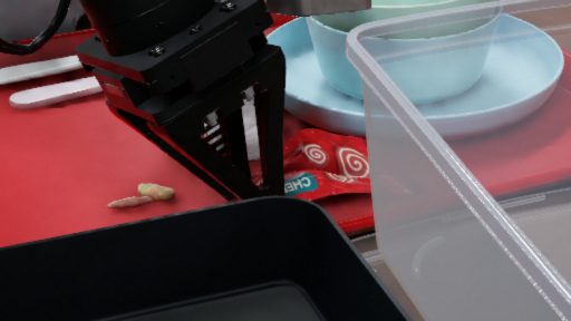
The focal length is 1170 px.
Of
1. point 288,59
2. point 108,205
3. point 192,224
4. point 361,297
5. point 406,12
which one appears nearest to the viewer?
point 361,297

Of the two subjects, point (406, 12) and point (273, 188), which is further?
point (406, 12)

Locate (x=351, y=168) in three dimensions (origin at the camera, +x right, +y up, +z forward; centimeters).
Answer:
(3.5, -0.4, 61.5)

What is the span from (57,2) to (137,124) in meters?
0.233

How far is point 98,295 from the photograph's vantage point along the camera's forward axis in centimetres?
50.8

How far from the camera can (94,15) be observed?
52.2 cm

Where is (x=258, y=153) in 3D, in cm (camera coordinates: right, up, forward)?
(-1.5, 0.4, 63.4)

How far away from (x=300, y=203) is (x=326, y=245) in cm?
2.5

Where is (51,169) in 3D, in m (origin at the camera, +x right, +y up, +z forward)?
(-0.127, -0.005, 0.636)

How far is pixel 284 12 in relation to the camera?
21.85 inches

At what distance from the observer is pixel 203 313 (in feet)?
1.690

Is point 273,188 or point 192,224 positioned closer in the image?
point 192,224

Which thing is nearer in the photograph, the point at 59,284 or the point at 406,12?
the point at 59,284

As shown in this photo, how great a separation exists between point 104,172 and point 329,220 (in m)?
0.176

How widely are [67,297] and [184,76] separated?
0.107m

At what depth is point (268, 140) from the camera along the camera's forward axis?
0.549m

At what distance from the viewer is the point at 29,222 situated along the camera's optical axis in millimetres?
587

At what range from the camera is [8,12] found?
0.759 metres

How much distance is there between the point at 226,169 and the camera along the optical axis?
54.1cm

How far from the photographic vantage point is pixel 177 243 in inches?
20.20

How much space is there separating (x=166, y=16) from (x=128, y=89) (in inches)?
1.49

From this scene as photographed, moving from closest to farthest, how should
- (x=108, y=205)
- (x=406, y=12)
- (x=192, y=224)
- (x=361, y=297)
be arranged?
(x=361, y=297), (x=192, y=224), (x=108, y=205), (x=406, y=12)

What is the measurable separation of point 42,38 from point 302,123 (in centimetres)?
19.9
